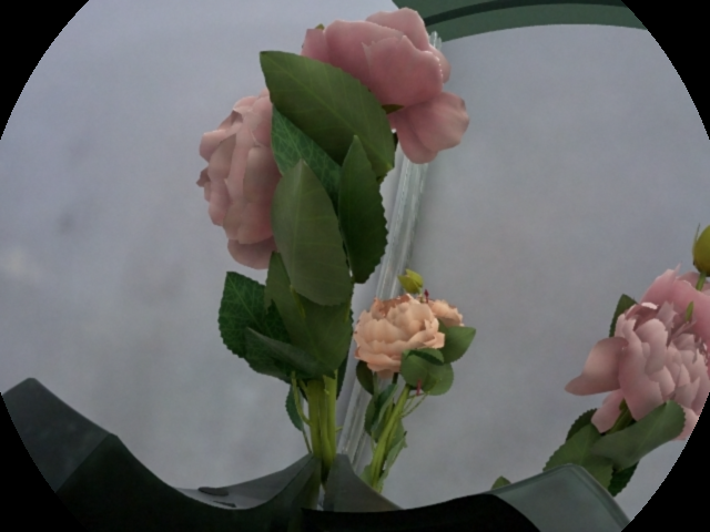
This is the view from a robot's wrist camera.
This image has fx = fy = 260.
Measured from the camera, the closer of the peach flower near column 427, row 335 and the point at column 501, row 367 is the peach flower near column 427, row 335.
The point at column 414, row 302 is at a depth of 202mm.
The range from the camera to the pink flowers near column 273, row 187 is 73mm.
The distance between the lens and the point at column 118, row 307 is 139mm.
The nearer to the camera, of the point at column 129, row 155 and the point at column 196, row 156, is the point at column 129, row 155.
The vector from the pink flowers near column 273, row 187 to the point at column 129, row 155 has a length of 169mm.
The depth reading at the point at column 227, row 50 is 165mm.
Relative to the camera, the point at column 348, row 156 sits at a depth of 69mm.
